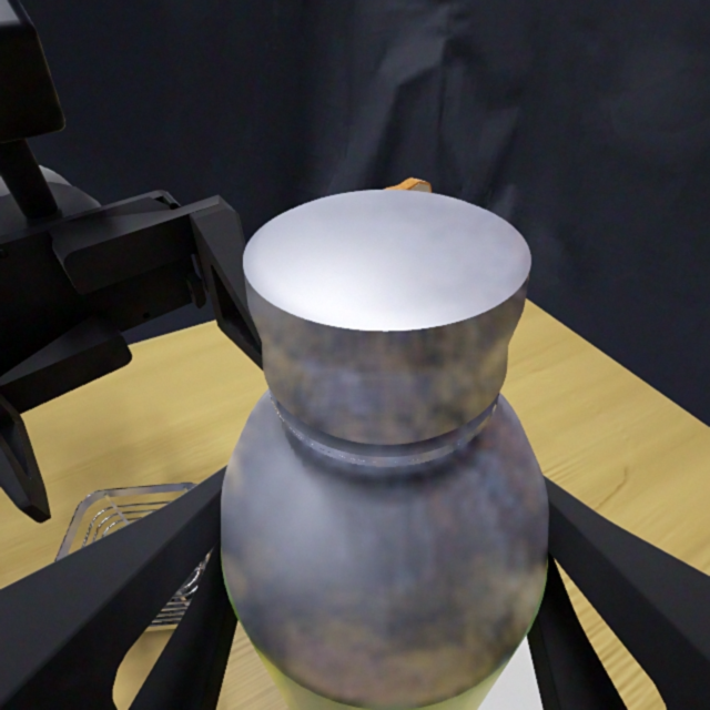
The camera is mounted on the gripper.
the wire cutlery holder at pixel [138, 489] z distance from camera = 34.5 cm
the surface at [548, 386] distance from viewpoint = 54.4 cm
farther target (the surface at [198, 374], the surface at [666, 537]) = the surface at [198, 374]
the surface at [232, 314] distance to camera = 22.2 cm
range to the surface at [221, 472] = 9.5 cm
which nearer the surface at [28, 660] vs the surface at [198, 475] = the surface at [28, 660]
